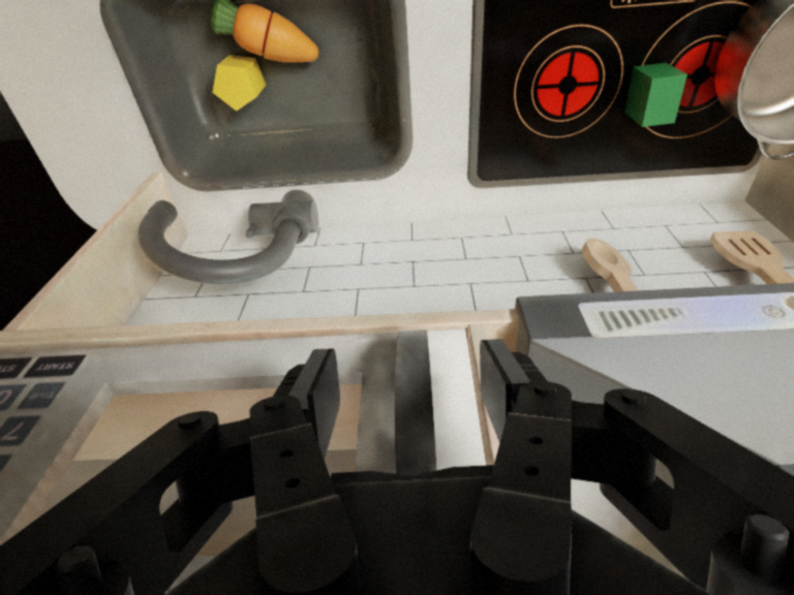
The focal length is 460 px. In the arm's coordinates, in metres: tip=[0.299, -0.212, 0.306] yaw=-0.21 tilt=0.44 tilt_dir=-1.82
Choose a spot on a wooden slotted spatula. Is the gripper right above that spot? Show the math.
Wooden slotted spatula: at (766, 263)
Where the gripper would land: (400, 93)
Offset right in the picture: about 0.278 m
Offset up in the picture: about -0.108 m
Picture right, in the arm's axes = (cos(yaw), sin(yaw)) = (cos(-0.21), sin(-0.21)) = (0.978, -0.208)
Picture up, in the arm's axes = (-sin(yaw), cos(yaw)) = (0.208, 0.978)
Move = offset right * picture right + offset up * picture up = 0.278 * (0.978, -0.208) + (-0.108) * (0.208, 0.978) = (0.249, -0.163) m
Goal = tip + move = (0.299, -0.212) + (0.249, -0.163) = (0.548, -0.375) m
Distance to move = sqrt(0.249^2 + (-0.163)^2) = 0.298 m
Lined up (within 0.02 m)? 0.298 >= 0.02, so no
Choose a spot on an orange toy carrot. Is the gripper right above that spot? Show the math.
Orange toy carrot: at (300, 48)
Where the gripper would land: (400, 93)
Offset right in the picture: about -0.087 m
Offset up in the picture: about 0.034 m
Picture right, in the arm's axes = (cos(yaw), sin(yaw)) = (cos(-0.21), sin(-0.21)) = (0.978, -0.208)
Picture up, in the arm's axes = (-sin(yaw), cos(yaw)) = (0.208, 0.978)
Move = offset right * picture right + offset up * picture up = -0.087 * (0.978, -0.208) + 0.034 * (0.208, 0.978) = (-0.078, 0.051) m
Goal = tip + move = (0.299, -0.212) + (-0.078, 0.051) = (0.221, -0.161) m
Distance to move = sqrt((-0.078)^2 + 0.051^2) = 0.093 m
Lined up (within 0.02 m)? 0.093 >= 0.02, so no
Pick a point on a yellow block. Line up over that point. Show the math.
Yellow block: at (244, 83)
Where the gripper would land: (400, 93)
Offset right in the picture: about -0.140 m
Offset up in the picture: about 0.011 m
Picture right, in the arm's axes = (cos(yaw), sin(yaw)) = (cos(-0.21), sin(-0.21)) = (0.978, -0.208)
Picture up, in the arm's axes = (-sin(yaw), cos(yaw)) = (0.208, 0.978)
Move = offset right * picture right + offset up * picture up = -0.140 * (0.978, -0.208) + 0.011 * (0.208, 0.978) = (-0.135, 0.040) m
Goal = tip + move = (0.299, -0.212) + (-0.135, 0.040) = (0.164, -0.172) m
Distance to move = sqrt((-0.135)^2 + 0.040^2) = 0.141 m
Already lined up (within 0.02 m)? 0.141 >= 0.02, so no
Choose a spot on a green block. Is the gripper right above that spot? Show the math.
Green block: at (657, 92)
Where the gripper would land: (400, 93)
Offset right in the picture: about 0.204 m
Offset up in the picture: about -0.003 m
Picture right, in the arm's axes = (cos(yaw), sin(yaw)) = (cos(-0.21), sin(-0.21)) = (0.978, -0.208)
Picture up, in the arm's axes = (-sin(yaw), cos(yaw)) = (0.208, 0.978)
Move = offset right * picture right + offset up * picture up = 0.204 * (0.978, -0.208) + (-0.003) * (0.208, 0.978) = (0.199, -0.045) m
Goal = tip + move = (0.299, -0.212) + (0.199, -0.045) = (0.498, -0.257) m
Distance to move = sqrt(0.199^2 + (-0.045)^2) = 0.204 m
Lined up (within 0.02 m)? 0.204 >= 0.02, so no
